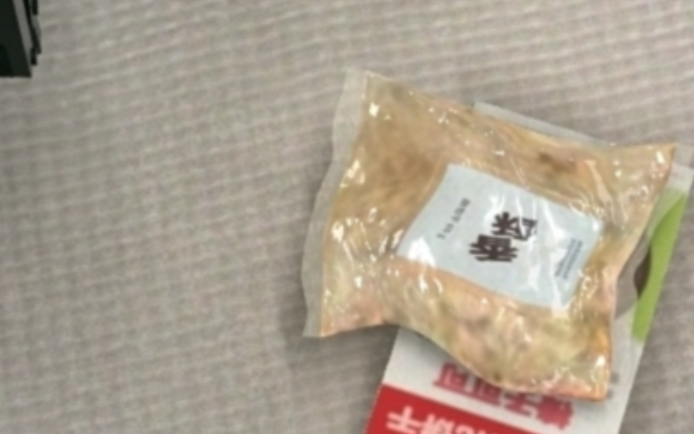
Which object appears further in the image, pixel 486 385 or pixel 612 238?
pixel 486 385

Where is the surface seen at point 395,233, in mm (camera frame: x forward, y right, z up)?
(364, 18, -6)

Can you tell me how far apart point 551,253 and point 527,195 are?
2.3cm

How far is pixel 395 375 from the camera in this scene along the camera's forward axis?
0.390 meters

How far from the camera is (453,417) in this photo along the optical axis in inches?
15.14

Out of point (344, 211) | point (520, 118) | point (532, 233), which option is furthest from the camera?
point (520, 118)

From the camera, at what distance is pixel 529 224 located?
35.2 centimetres

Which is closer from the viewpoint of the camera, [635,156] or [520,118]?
[635,156]

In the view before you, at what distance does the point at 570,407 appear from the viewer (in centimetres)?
38.1

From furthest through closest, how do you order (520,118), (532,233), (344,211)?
(520,118) → (344,211) → (532,233)

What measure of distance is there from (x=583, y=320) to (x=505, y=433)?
6.1 centimetres

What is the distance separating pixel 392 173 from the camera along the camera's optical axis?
0.372 meters

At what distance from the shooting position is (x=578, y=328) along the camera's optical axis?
0.354 m

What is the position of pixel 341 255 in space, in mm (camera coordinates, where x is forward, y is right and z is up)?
(373, -2, -15)

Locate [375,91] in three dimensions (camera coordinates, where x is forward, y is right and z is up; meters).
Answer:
(0.386, 0.011, 0.050)

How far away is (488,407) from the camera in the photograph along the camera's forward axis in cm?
38.4

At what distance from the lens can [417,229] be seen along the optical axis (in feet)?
1.180

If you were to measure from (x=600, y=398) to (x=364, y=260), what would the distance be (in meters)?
0.105

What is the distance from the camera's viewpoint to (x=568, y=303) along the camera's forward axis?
353 mm

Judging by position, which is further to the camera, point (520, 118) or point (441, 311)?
point (520, 118)

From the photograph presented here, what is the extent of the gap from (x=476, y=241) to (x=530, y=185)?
0.030 m

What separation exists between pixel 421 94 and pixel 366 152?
32mm
